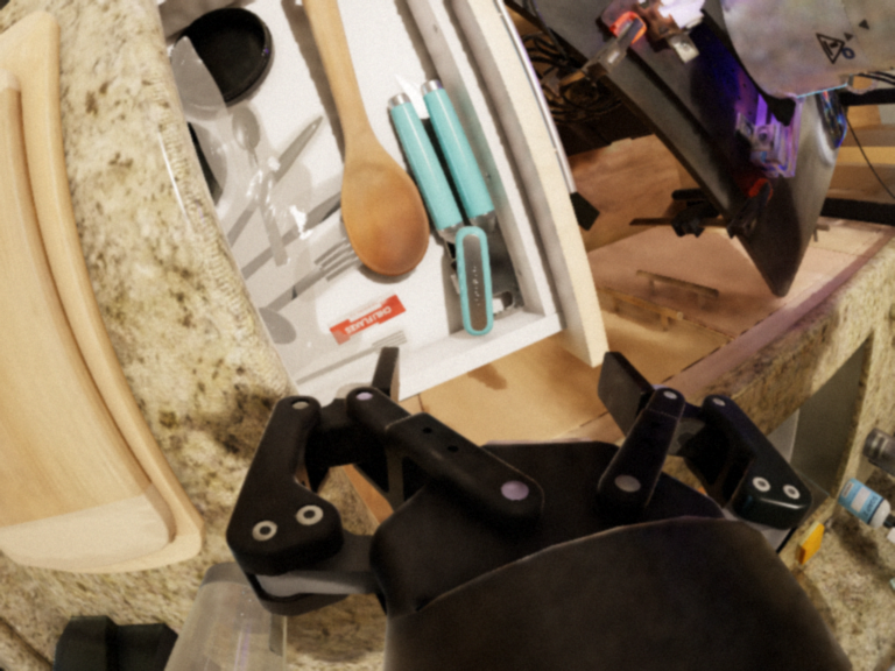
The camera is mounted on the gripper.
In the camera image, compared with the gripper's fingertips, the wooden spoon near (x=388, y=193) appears higher.
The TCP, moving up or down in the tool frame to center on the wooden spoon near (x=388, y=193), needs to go 6.8 cm up.
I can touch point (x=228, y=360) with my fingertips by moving 14.9 cm left, 1.5 cm down and 2.9 cm forward.
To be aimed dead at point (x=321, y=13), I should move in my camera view up.
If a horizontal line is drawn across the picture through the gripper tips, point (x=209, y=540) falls below it.
